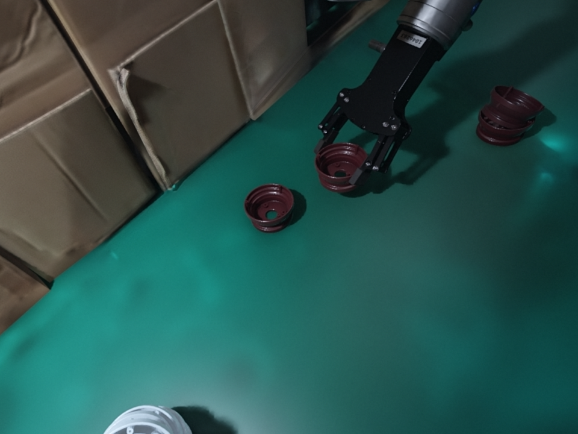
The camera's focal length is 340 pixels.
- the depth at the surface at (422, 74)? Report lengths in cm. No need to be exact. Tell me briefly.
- Close to 35 centimetres.
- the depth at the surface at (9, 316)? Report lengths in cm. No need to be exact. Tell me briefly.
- Close to 36 centimetres.
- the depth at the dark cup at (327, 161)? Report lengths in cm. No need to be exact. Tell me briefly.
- Close to 42 centimetres.
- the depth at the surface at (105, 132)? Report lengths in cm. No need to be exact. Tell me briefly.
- Close to 36 centimetres.
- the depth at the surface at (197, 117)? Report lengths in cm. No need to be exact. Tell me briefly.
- Close to 46 centimetres.
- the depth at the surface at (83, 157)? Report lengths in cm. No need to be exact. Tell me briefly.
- Close to 35 centimetres.
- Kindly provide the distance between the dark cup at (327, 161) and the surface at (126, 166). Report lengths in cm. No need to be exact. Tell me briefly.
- About 24 centimetres, straight-line.
